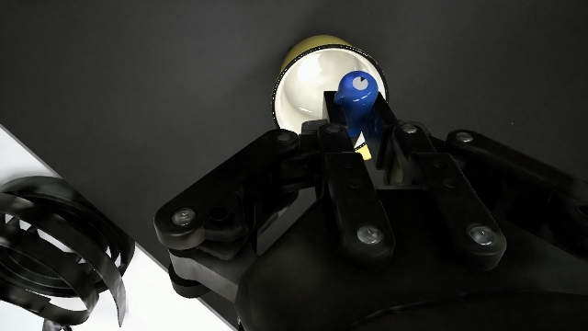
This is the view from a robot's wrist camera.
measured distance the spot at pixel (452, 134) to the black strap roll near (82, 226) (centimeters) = 47.1
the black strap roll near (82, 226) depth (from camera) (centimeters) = 44.2
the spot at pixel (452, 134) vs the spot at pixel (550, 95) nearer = spot at pixel (452, 134)
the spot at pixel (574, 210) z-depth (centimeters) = 8.9
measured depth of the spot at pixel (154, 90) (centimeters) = 35.5
